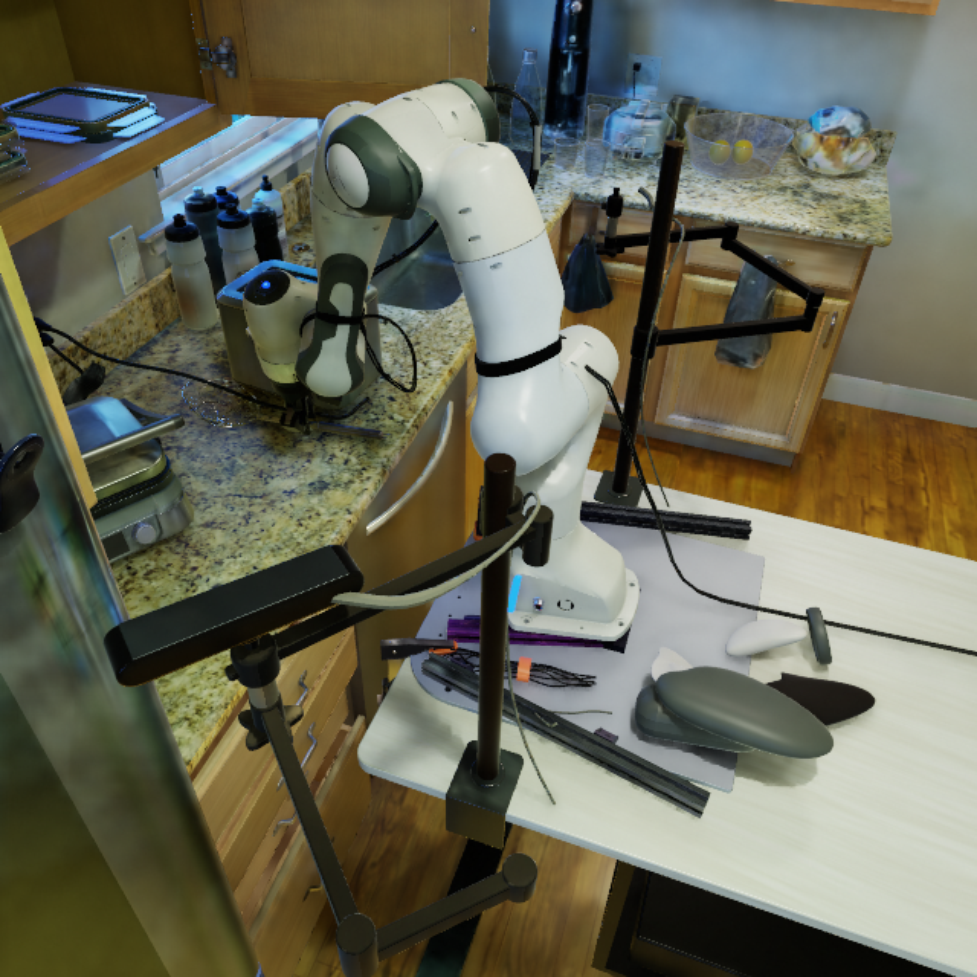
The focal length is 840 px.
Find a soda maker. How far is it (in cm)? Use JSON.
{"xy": [564, 81], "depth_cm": 270.2}
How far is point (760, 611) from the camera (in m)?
1.230
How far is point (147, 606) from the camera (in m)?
1.215
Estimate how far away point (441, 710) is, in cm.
112.2
